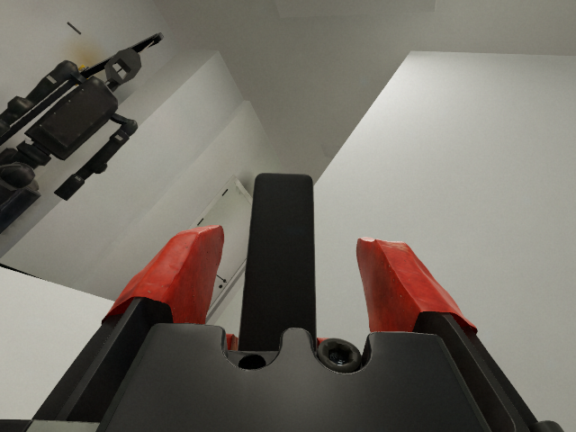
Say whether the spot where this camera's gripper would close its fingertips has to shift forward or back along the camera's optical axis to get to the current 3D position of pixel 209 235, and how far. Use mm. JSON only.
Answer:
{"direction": "back", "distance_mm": 20}

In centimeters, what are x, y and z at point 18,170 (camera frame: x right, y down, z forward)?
(-132.4, -22.3, 143.8)

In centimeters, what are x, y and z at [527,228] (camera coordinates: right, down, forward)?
(94.9, 4.8, 115.8)

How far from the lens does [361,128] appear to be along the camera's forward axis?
1.763m

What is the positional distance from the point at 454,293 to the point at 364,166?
2.553ft

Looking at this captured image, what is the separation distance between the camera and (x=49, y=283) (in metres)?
0.613

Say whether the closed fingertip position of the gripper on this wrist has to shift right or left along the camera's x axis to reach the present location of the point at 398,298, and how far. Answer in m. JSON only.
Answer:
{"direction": "right", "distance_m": 0.027}

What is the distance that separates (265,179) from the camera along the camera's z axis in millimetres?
128

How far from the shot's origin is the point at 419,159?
4.926ft

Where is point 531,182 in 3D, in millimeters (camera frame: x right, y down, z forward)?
(1042, -144, 1253)

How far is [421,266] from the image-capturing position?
0.081 meters

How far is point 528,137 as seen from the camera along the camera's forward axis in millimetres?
1372

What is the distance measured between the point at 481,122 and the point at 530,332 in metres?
1.030

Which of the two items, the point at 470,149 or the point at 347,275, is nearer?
the point at 347,275

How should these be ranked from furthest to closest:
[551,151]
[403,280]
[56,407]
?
[551,151] > [403,280] > [56,407]

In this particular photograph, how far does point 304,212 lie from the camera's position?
0.394ft

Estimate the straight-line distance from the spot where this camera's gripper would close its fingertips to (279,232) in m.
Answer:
0.004

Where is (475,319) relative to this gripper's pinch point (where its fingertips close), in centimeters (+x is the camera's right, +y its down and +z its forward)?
(67.2, 36.5, 93.5)

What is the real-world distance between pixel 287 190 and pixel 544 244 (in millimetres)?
1387

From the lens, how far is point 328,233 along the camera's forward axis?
1.439m

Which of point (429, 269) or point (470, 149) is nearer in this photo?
point (429, 269)

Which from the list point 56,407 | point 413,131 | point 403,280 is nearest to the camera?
point 56,407

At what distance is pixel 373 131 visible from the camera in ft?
5.627

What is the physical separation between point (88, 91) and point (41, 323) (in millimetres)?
1548

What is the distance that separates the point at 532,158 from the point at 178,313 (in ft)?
5.551

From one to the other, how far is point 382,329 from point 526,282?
4.285 ft

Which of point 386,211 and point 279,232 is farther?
point 386,211
